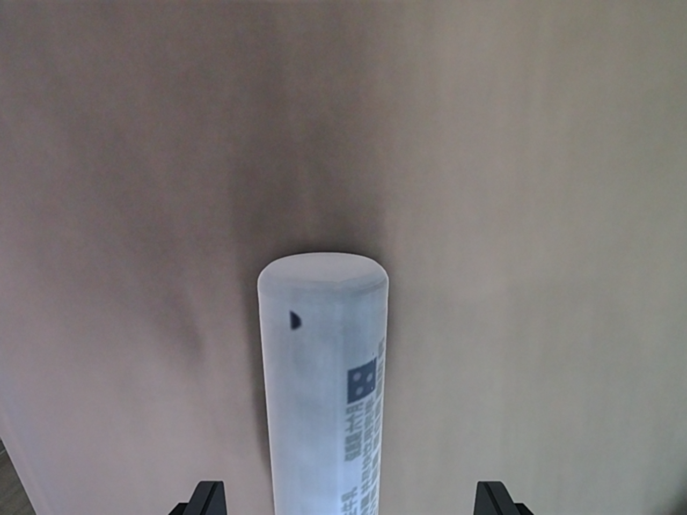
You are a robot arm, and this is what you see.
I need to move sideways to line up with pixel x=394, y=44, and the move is 1.8 centimetres to the right.
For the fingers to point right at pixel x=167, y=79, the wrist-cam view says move up.
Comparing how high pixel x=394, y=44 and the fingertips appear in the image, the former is higher.
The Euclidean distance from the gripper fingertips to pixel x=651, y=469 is 20.0 centimetres.
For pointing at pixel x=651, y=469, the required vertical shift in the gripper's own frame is down.
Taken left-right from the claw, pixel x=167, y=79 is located 7.4 centimetres to the left.
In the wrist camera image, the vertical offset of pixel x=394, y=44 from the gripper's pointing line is 16.0 centimetres up.
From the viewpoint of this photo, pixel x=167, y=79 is 12.3 centimetres away.
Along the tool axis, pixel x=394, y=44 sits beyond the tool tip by 5.2 centimetres.
